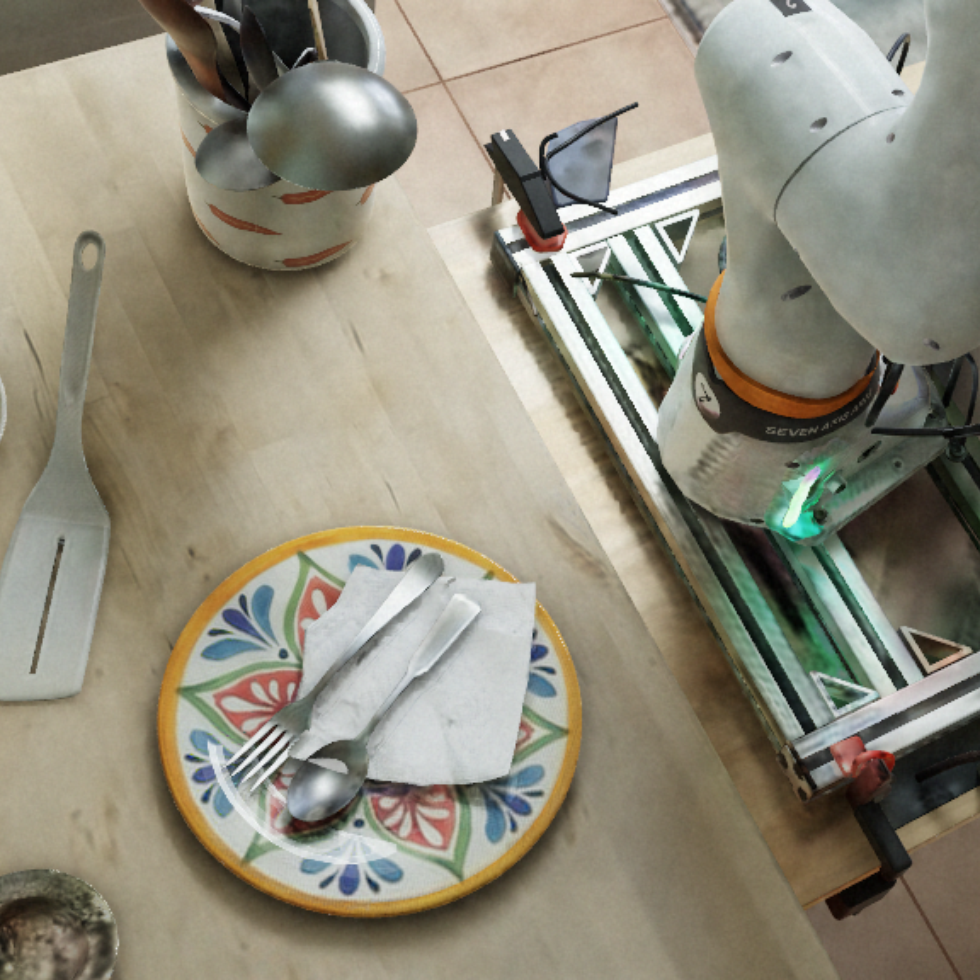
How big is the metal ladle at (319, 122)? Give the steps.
Physical span: about 9.5 cm
Opposite edges: (255, 101), (411, 153)
Span in pixels = sqrt((411 - 255)^2 + (153 - 101)^2) = 164 px
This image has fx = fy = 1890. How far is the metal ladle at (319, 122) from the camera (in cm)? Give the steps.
Depth = focal length * physical span / span in pixels = 1890 * 9.5 / 164 = 109.5 cm
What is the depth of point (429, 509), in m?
1.32
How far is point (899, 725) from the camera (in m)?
1.36
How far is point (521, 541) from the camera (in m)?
1.32
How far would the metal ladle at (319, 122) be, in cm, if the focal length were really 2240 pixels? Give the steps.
Depth = focal length * physical span / span in pixels = 2240 * 9.5 / 164 = 129.8 cm
